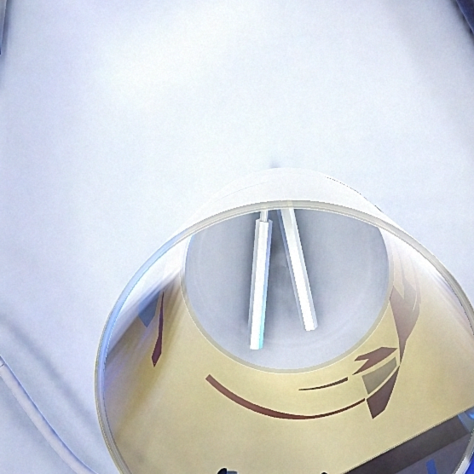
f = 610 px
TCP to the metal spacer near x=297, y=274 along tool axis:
10.2 centimeters.
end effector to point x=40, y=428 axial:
7.9 centimeters.
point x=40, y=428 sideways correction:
Left 7.7 centimeters.
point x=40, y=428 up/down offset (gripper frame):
Down 6.4 centimeters.
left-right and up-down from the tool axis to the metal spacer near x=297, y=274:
Right 0.7 centimeters, down 1.9 centimeters.
